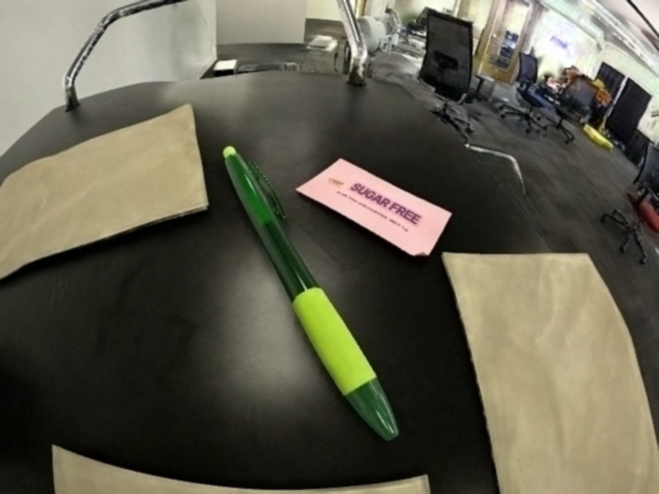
the brown paper at (166, 171) distance from lens - 12.6cm.
pixel (584, 368) distance from lens - 8.0cm.
the pink sweetener sachet at (365, 190) distance from lens - 12.8cm.
the green pen at (341, 363) distance from lens - 7.2cm.
pixel (181, 412) distance from lens - 6.6cm.
pixel (125, 344) distance from lens - 7.5cm.
